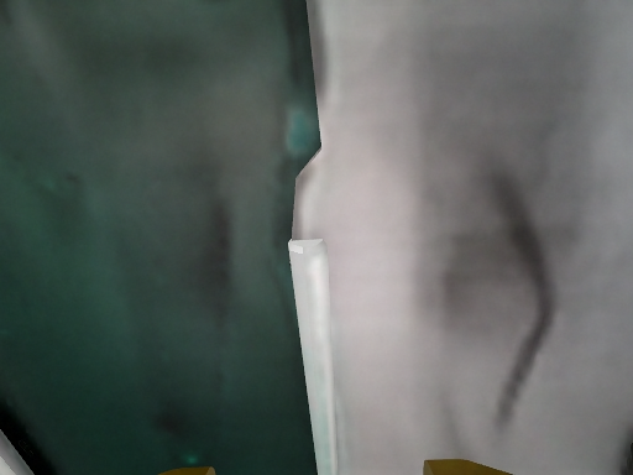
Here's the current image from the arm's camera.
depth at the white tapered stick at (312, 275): 0.10m
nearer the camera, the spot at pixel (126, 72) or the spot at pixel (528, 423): the spot at pixel (126, 72)
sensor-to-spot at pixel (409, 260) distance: 0.10m
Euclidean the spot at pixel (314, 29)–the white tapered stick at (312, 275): 0.03m
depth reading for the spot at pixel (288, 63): 0.10m
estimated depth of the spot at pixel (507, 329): 0.11m
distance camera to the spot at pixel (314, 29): 0.09m
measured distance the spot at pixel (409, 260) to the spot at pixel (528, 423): 0.04m
